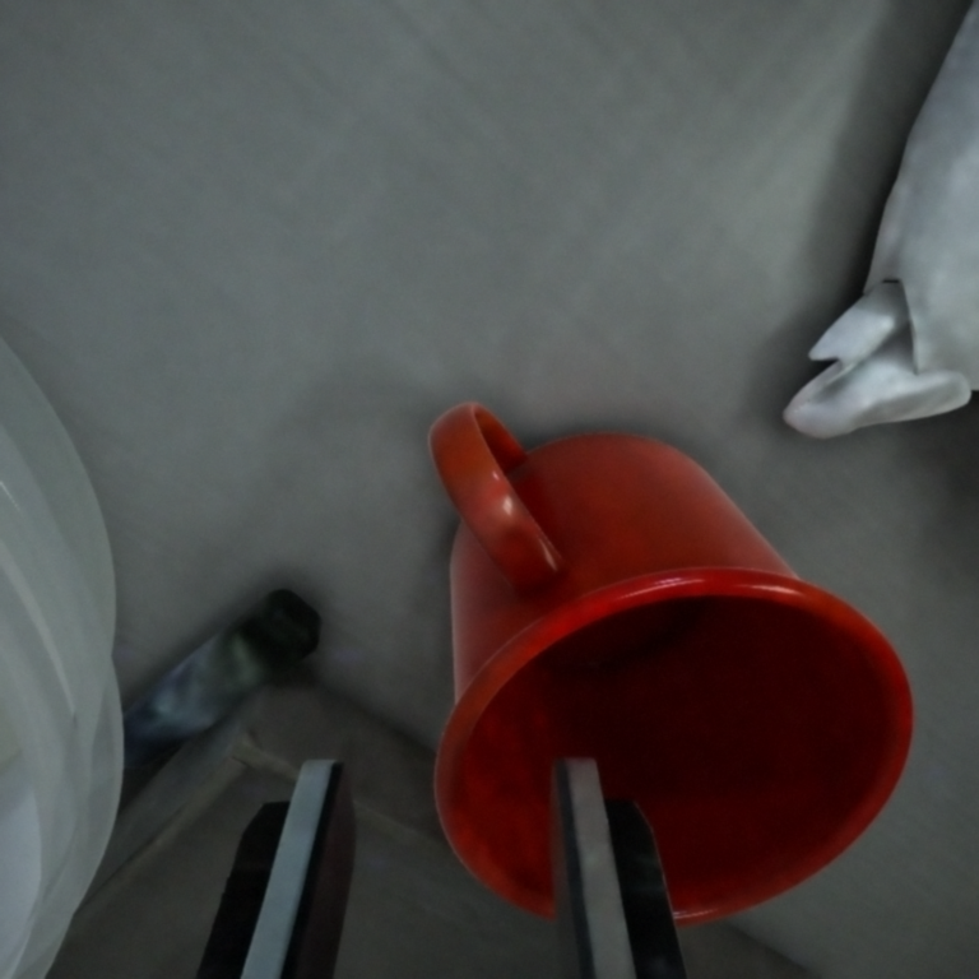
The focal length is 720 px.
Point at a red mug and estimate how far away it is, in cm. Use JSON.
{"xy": [653, 644], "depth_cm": 22.0}
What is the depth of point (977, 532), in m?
0.215
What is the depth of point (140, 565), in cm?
19.8
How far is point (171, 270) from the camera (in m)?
0.165
